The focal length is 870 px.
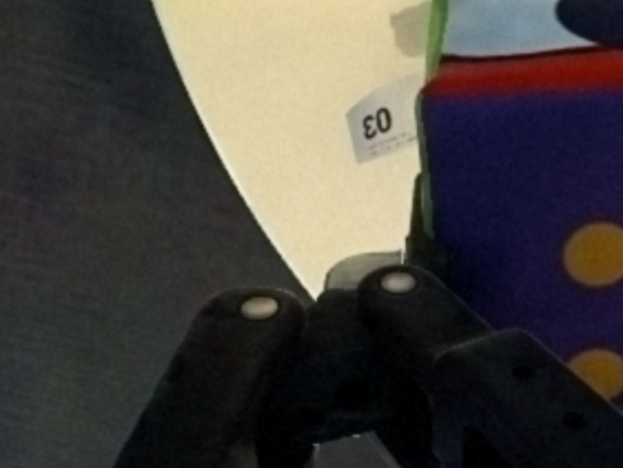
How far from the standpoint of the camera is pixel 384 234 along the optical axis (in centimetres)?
43.6

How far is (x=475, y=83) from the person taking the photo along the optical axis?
0.398ft

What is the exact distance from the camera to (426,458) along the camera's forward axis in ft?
0.394

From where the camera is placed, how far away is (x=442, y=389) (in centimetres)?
9.9

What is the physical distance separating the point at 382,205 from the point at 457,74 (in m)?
0.303

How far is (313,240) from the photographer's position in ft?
1.453

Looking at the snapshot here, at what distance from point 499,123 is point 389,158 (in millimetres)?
295

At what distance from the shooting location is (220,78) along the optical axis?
0.407 meters

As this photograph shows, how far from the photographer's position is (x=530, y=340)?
9.7 cm

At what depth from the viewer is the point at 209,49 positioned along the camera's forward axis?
0.401 meters

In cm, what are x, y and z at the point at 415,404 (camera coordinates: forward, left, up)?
(12.4, -1.5, -2.5)

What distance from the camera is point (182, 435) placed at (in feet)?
0.312

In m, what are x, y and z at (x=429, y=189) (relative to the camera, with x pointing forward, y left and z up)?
(0.129, -0.018, 0.007)

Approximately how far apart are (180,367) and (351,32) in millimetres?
302

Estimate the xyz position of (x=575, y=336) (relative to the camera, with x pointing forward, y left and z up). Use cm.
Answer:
(13.5, -4.3, -1.6)
